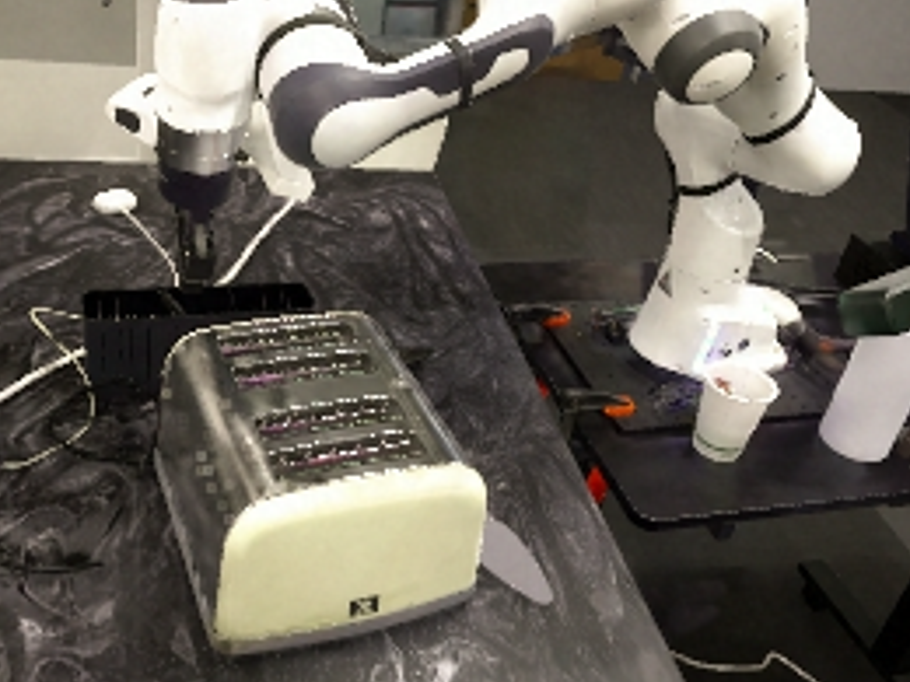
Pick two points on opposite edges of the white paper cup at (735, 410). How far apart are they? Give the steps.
Actual size ≈ 12.8 cm
Edge pixels: (727, 460), (743, 364)
Apparent size = √((743 − 727)² + (460 − 364)²) = 97 px
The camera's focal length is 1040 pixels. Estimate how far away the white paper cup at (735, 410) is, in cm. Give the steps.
Depth = focal length × actual size / apparent size = 1040 × 12.8 / 97 = 137.2 cm
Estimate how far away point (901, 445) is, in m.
1.414
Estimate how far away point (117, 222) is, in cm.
152.2
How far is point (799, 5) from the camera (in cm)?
106.2
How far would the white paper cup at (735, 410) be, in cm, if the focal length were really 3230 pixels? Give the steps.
Depth = focal length × actual size / apparent size = 3230 × 12.8 / 97 = 426.2 cm
